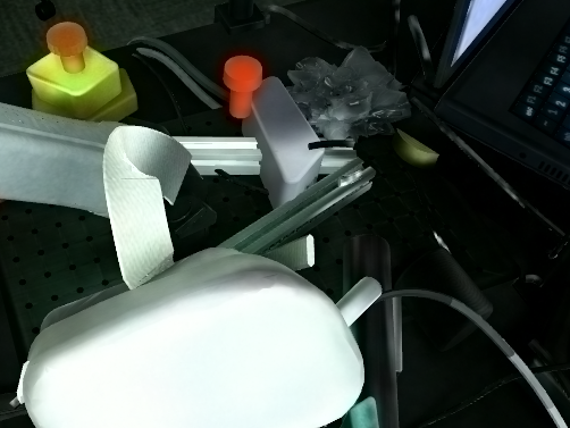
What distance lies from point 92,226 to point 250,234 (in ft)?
0.502

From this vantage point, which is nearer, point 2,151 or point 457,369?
point 2,151

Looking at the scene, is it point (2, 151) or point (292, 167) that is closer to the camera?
point (2, 151)

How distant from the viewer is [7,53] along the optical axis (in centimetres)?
189.2

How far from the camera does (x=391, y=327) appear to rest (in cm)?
54.8

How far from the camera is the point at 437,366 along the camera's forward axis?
57.3cm

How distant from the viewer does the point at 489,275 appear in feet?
2.044

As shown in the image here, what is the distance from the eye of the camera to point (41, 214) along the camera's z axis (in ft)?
1.965

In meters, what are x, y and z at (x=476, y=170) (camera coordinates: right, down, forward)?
(0.179, -0.039, 0.660)

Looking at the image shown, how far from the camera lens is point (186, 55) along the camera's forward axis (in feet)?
2.577

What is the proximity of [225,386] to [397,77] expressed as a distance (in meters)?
0.577

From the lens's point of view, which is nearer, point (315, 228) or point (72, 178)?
point (72, 178)

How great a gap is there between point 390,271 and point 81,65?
36.7 cm

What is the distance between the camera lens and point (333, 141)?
59.0cm

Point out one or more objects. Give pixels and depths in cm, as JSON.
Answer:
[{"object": "white vr headset", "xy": [206, 389], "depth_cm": 29.8}]

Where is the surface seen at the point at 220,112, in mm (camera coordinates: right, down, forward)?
(-72, -110, 712)

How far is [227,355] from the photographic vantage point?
0.980 feet

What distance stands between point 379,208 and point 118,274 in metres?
0.263
